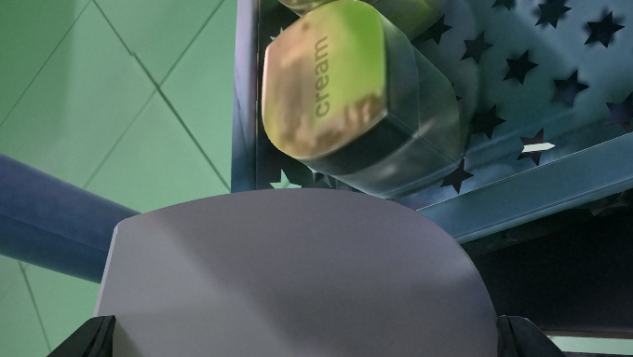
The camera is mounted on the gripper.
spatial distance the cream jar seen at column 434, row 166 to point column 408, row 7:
2.2 inches
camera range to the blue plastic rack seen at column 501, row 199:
6.9 inches
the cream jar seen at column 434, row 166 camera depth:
9.1 inches
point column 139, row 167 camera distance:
54.4 inches
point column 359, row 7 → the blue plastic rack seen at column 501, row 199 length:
3.2 inches
